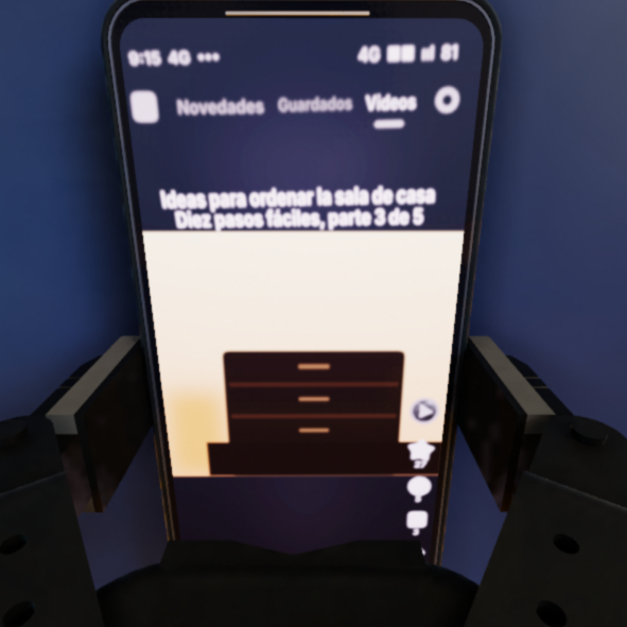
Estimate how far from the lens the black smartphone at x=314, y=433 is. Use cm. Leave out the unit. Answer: 11.3
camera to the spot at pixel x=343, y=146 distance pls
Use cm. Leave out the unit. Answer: 9.0
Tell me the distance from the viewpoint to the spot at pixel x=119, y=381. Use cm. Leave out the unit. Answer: 9.5
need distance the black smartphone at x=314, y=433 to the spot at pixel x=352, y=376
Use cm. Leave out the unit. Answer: 1.8
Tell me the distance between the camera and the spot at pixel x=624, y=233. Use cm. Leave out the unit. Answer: 11.6
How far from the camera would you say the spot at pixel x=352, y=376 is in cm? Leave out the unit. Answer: 10.7
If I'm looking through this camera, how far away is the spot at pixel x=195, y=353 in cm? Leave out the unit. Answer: 10.6
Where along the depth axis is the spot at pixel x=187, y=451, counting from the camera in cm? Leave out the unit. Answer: 11.5
